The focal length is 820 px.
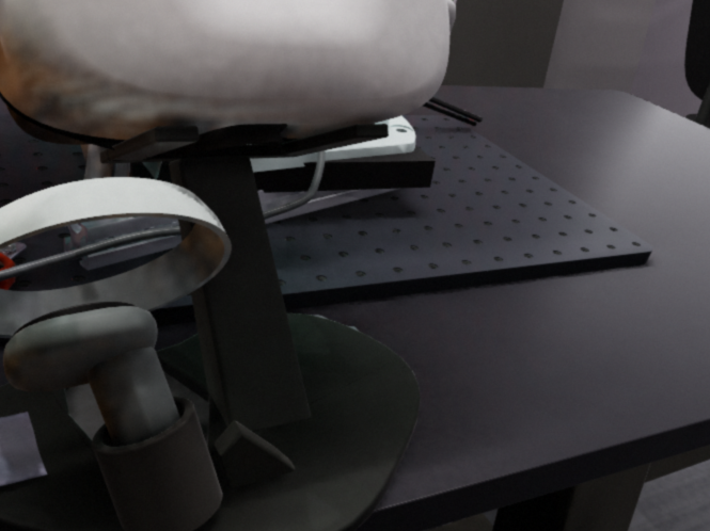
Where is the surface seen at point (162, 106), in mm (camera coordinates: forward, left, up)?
(263, 60, 51)

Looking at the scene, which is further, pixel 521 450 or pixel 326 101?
pixel 521 450

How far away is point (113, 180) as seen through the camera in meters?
0.258

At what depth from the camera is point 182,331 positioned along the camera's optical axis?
0.437 m

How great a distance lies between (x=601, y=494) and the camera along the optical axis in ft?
1.981

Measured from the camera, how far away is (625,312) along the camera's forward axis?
1.702 ft

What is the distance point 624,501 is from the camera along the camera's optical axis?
0.625 m

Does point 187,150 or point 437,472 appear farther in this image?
point 437,472

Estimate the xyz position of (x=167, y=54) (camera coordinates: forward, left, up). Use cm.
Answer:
(25.8, 5.8, 6.6)

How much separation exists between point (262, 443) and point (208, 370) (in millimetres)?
56

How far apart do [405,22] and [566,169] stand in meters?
0.498

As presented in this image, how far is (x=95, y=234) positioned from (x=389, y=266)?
169mm

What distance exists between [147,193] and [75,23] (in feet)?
0.182

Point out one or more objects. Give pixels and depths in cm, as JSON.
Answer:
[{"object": "white vr headset", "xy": [301, 11], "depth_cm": 27.2}, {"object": "vr hand controller", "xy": [44, 354], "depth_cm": 27.9}]

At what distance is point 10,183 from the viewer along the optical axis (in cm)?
53.7

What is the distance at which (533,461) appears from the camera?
379 mm

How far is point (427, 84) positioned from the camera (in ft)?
1.021

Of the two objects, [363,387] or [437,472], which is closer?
[437,472]
